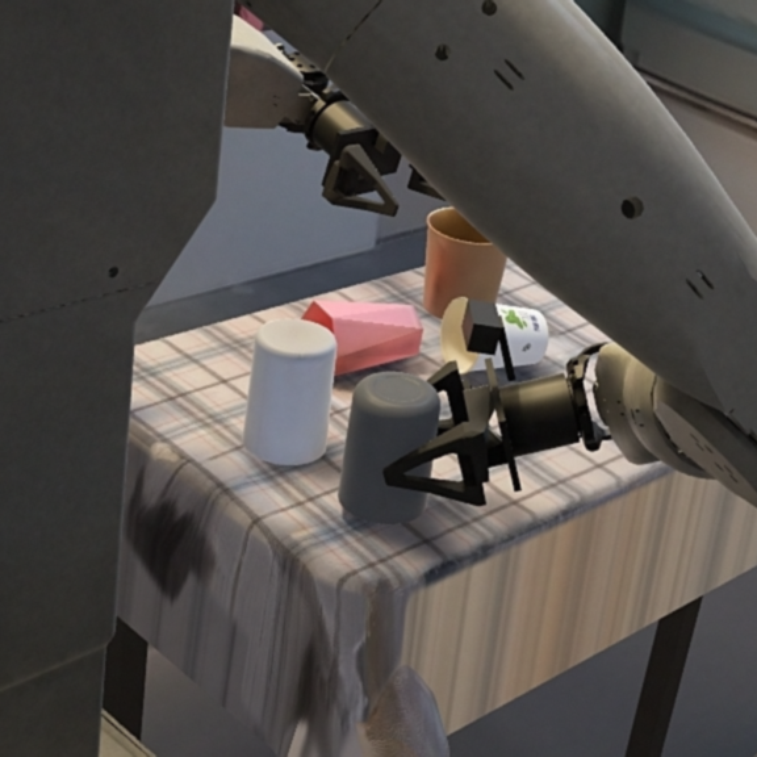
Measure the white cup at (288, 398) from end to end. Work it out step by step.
Physical span: about 12.2 cm
Edge pixels: (281, 465), (297, 319)
Span in pixels = sqrt((297 - 281)^2 + (465 - 319)^2) = 147 px
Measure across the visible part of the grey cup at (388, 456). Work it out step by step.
Physical span: about 12.1 cm
Edge pixels: (378, 524), (401, 372)
Span in pixels = sqrt((401 - 378)^2 + (524 - 372)^2) = 154 px
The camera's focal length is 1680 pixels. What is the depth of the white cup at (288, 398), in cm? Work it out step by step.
Depth = focal length * physical span / span in pixels = 1680 * 12.2 / 147 = 139.4 cm
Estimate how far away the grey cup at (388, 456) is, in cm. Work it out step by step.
Depth = focal length * physical span / span in pixels = 1680 * 12.1 / 154 = 132.0 cm
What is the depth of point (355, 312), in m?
1.54
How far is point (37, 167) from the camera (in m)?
1.00
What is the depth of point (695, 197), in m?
0.81
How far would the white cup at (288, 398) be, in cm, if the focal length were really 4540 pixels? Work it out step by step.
Depth = focal length * physical span / span in pixels = 4540 * 12.2 / 147 = 376.8 cm
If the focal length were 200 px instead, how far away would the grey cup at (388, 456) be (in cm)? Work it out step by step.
Depth = focal length * physical span / span in pixels = 200 * 12.1 / 154 = 15.7 cm
